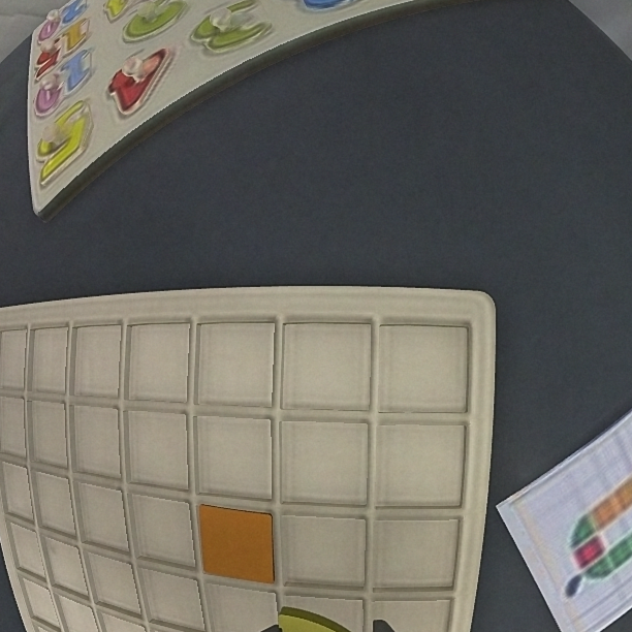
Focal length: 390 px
Relative to the camera, the puzzle board @ (301, 24) sits at a depth of 14.0cm.
Taking depth into account, the spot at (102, 337) and the spot at (242, 324) are 5.7cm apart.
Comparing the spot at (112, 345) with the spot at (427, 407), the nearer to the camera is the spot at (427, 407).
Depth-wise, of the spot at (177, 41) and the spot at (102, 337), the nearer is the spot at (102, 337).
From the look of it, the spot at (144, 497) is 11.6cm from the camera.
